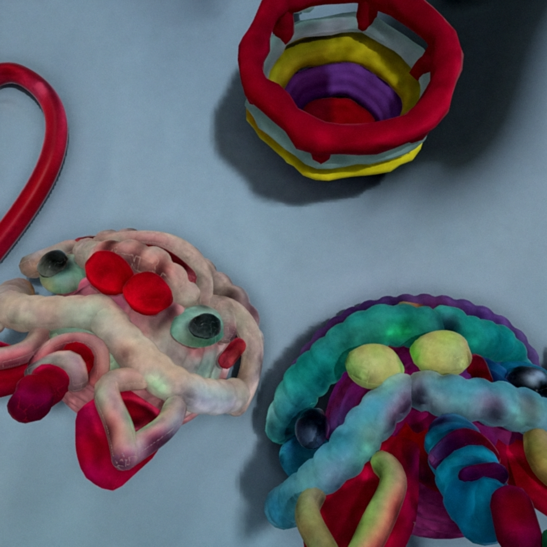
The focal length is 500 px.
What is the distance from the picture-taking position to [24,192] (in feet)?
0.65

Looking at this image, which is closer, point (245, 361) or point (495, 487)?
point (495, 487)

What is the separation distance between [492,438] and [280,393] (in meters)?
0.06

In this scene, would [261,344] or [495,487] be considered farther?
[261,344]

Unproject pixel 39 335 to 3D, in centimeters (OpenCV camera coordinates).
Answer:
(-6.7, 1.8, 14.5)

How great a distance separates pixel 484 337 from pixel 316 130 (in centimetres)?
8.0

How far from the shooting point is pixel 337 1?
179mm

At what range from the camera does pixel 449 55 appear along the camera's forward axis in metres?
0.16

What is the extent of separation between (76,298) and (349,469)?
0.09 m

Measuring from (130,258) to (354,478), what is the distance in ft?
0.30

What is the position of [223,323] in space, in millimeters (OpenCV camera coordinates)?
(-17, 16, 165)

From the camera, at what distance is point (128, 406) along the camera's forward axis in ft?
0.46

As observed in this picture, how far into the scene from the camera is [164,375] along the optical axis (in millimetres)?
144

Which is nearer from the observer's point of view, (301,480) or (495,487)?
(495,487)

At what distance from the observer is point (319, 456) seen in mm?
132

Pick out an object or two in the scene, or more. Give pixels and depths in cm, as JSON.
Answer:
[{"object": "teal lion head ornament", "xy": [473, 387], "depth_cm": 13.0}]

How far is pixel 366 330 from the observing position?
0.15 metres

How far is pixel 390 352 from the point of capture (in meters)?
0.14
